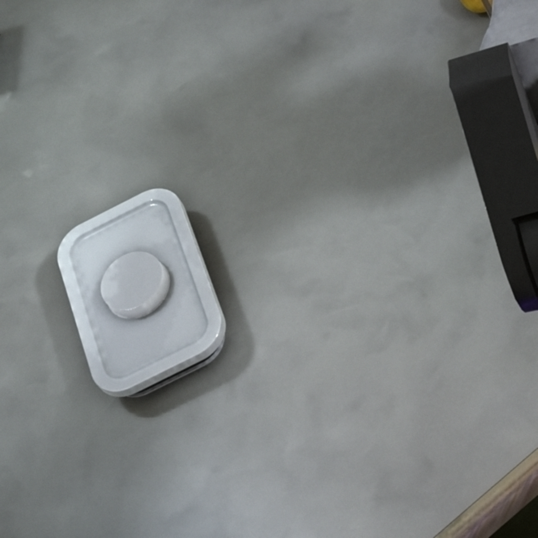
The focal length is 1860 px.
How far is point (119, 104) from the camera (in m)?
1.525
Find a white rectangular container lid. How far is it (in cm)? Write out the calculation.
Location: (156, 289)
Endpoints: (74, 318), (207, 270)
Apparent size = √((207 − 74)² + (318 − 270)²) = 141 px
Physical size ≈ 10.8 cm
Depth = focal length × physical size ÷ apparent size = 1860 × 10.8 ÷ 141 = 142.5 cm
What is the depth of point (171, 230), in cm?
139.9
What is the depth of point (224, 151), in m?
1.459
